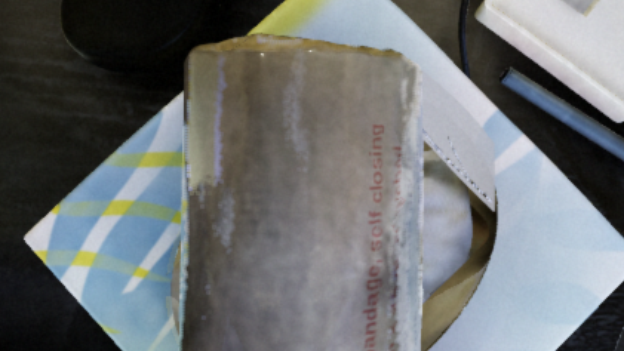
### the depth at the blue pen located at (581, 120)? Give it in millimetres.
Close to 248 mm.

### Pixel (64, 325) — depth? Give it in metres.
0.261 m, roughly.

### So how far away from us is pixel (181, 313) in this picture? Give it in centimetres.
Pixel (181, 313) sits about 9.9 cm away.

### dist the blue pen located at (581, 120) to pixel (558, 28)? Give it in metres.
Around 0.046 m, point to point.

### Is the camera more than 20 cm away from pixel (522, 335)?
No

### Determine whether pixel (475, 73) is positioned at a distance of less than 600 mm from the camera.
Yes

